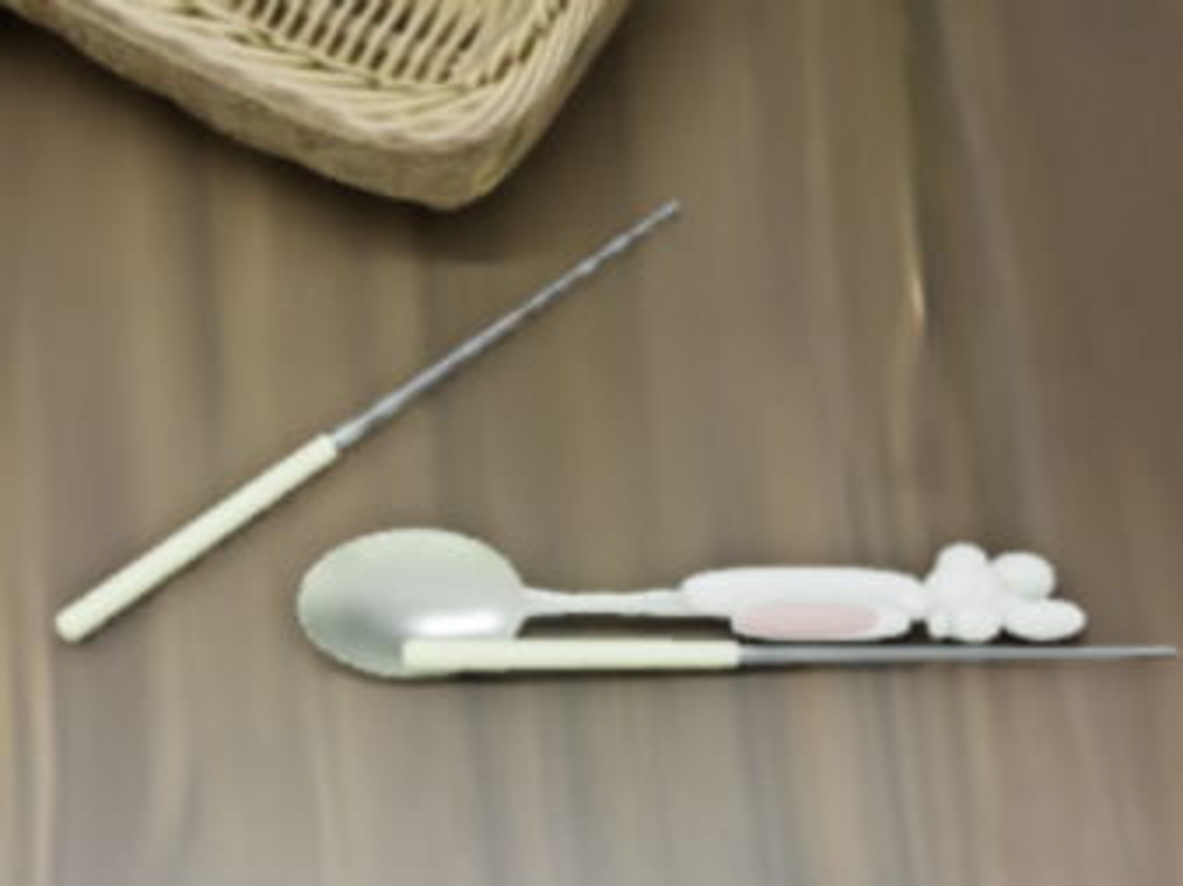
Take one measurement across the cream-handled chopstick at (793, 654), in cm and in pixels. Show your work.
Physical size ≈ 18.8 cm
Edges: (403, 654), (1179, 654)
Size in the image = 1179 − 403 = 776 px
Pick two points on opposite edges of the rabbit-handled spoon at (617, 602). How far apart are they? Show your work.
Physical size ≈ 18.5 cm
Edges: (298, 602), (1070, 602)
Size in the image = 1070 − 298 = 772 px
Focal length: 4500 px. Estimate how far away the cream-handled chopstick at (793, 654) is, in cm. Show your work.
Depth = focal length × physical size ÷ size in the image = 4500 × 18.8 ÷ 776 = 109.0 cm
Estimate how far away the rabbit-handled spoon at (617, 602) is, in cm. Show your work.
Depth = focal length × physical size ÷ size in the image = 4500 × 18.5 ÷ 772 = 107.8 cm
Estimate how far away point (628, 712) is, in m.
1.076
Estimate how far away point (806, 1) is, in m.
1.146
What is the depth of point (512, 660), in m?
1.066
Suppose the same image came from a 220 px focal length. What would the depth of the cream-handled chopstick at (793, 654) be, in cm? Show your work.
Depth = focal length × physical size ÷ size in the image = 220 × 18.8 ÷ 776 = 5.3 cm
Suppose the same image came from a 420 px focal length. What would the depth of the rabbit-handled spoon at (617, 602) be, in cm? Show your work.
Depth = focal length × physical size ÷ size in the image = 420 × 18.5 ÷ 772 = 10.1 cm
